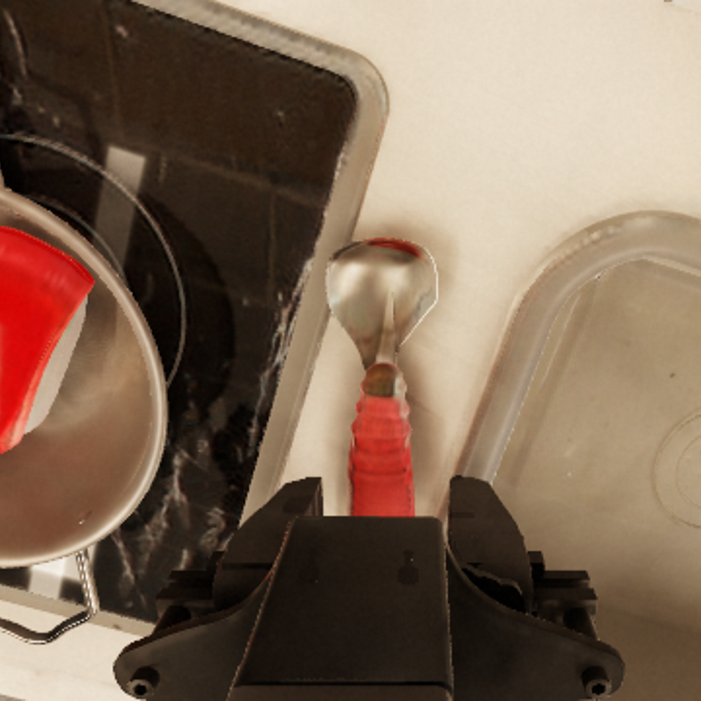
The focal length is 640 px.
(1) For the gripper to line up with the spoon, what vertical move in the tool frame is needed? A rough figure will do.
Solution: up by 6 centimeters
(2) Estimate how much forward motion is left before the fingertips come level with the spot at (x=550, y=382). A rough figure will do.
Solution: roughly 8 centimeters
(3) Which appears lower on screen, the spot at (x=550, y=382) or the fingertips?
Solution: the fingertips
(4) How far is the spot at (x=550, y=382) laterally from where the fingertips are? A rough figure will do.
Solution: right by 6 centimeters
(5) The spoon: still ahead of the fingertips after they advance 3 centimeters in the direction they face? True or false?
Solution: false
